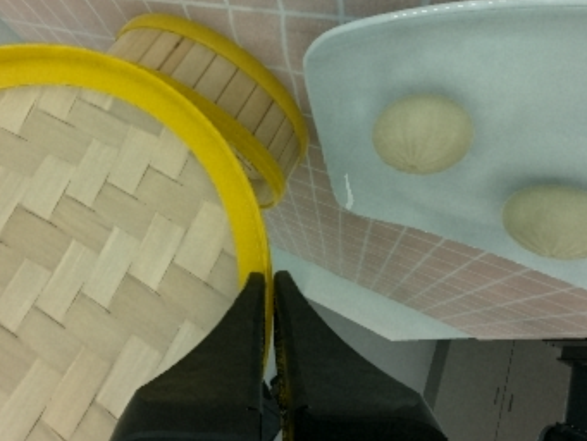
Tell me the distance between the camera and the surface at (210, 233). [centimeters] 13.4 centimetres
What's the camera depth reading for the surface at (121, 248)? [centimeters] 13.7 centimetres
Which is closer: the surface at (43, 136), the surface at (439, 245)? the surface at (43, 136)
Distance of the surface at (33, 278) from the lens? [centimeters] 13.4 centimetres
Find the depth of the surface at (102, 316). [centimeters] 13.4 centimetres
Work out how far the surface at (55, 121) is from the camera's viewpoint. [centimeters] 13.1 centimetres
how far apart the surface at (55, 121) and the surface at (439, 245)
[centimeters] 40.1 centimetres
